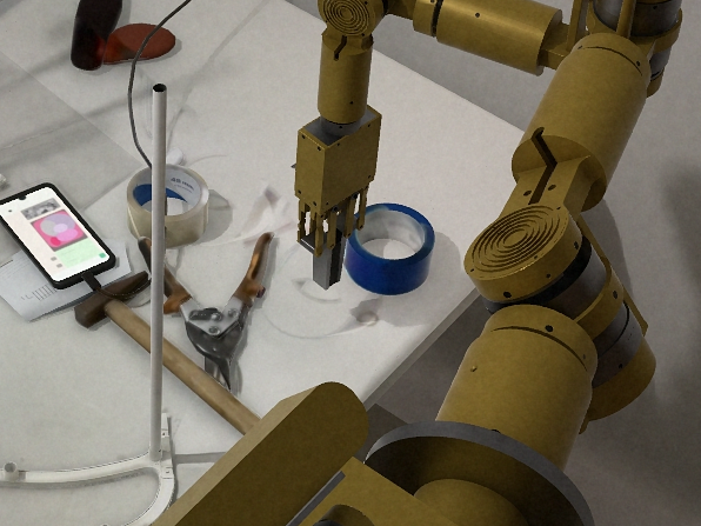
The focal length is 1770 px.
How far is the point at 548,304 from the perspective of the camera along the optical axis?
1.363 m

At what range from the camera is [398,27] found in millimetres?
2365

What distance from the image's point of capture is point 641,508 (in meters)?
2.632

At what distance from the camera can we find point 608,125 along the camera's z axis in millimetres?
1457

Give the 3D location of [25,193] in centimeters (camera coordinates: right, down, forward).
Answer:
(-38.6, -8.2, 210.4)

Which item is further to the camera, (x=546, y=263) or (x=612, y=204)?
(x=612, y=204)

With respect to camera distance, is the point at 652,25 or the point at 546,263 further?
the point at 652,25

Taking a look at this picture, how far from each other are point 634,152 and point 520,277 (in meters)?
0.920

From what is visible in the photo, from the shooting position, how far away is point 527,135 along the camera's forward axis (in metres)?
1.453

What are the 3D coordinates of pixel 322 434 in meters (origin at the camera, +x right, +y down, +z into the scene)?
(-0.015, 0.094, 0.973)

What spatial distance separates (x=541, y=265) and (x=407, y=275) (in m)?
0.696

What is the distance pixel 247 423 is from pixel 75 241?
12.85 inches

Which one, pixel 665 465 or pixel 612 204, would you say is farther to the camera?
pixel 665 465

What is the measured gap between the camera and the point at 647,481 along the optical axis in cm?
258.8

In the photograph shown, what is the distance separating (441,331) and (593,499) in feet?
2.375

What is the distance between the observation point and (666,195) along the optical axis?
7.351ft

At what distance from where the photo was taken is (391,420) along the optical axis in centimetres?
287.9
